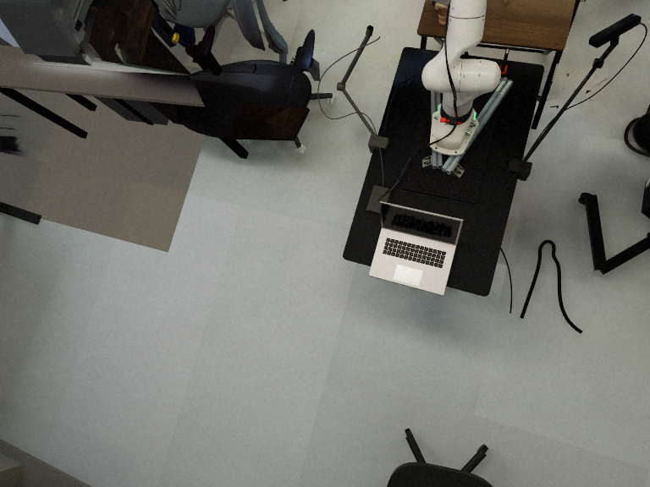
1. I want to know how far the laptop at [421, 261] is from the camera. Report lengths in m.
1.87
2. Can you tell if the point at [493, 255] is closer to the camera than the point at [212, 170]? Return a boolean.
True
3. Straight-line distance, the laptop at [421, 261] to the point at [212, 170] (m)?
1.70
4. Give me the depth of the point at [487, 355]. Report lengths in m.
2.45
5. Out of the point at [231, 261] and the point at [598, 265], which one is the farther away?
point at [231, 261]
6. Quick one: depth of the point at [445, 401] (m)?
2.45
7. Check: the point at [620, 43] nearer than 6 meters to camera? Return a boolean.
True
